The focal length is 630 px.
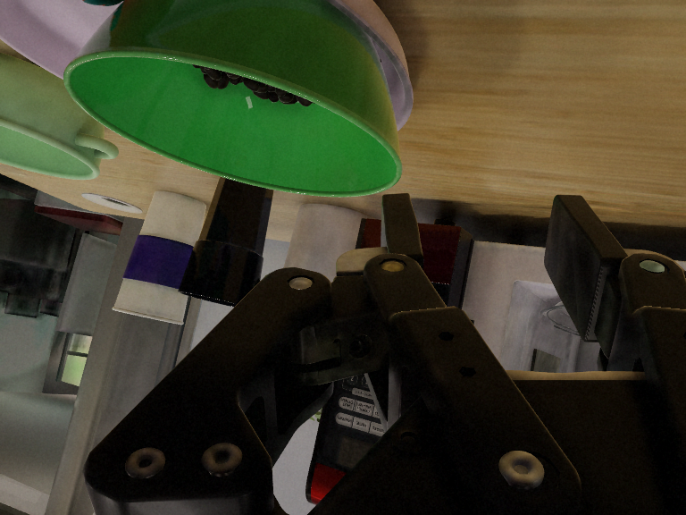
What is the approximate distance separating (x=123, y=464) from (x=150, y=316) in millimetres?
711

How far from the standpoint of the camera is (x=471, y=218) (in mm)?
612

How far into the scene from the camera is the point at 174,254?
0.78 meters

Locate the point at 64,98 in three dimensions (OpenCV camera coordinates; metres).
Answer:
(-0.209, -0.119, 0.474)

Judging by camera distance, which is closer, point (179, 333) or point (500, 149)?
point (500, 149)

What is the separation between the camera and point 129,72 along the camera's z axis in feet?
1.05

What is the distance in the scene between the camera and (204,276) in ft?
1.93

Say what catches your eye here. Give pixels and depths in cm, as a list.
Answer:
- white cup [161, 258]: 77.6 cm

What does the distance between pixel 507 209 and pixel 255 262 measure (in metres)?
0.24

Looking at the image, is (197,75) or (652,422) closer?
(652,422)

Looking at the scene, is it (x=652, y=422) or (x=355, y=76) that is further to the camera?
(x=355, y=76)

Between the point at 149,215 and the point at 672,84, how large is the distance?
25.21 inches

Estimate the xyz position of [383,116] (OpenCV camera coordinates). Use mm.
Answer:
(17, -58, 262)

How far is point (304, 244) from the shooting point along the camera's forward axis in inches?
26.52

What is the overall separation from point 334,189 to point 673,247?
356 millimetres

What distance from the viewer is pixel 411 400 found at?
107 mm

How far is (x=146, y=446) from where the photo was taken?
0.09 meters

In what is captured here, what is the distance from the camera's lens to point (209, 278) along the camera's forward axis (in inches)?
23.11
